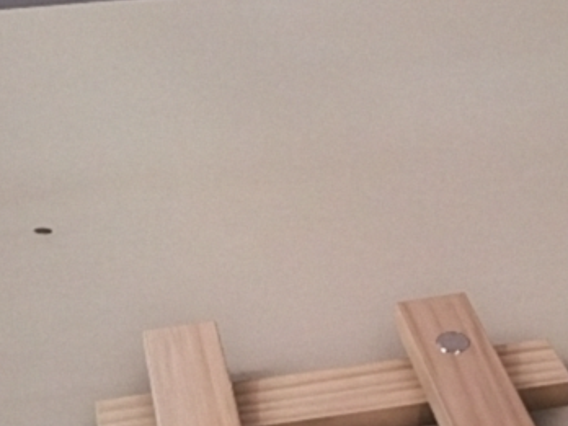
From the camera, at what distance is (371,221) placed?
14.83 inches

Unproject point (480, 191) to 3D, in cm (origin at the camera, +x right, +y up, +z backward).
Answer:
(5.9, 0.6, -39.0)

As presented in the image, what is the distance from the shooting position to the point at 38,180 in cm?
40.7

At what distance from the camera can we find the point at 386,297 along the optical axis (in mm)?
340

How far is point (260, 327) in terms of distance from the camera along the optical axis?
33.0 centimetres

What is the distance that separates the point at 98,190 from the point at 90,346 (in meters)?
0.09

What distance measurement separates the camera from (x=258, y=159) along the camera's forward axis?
0.41 metres

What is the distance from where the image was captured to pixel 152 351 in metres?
0.29

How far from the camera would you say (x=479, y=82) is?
461mm

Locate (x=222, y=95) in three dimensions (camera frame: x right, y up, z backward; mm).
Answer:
(-22, 41, -459)

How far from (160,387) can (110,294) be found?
68 mm

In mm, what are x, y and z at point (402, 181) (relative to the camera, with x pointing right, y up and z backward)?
(36, 9, -397)

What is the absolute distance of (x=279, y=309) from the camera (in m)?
0.34

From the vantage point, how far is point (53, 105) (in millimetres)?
457
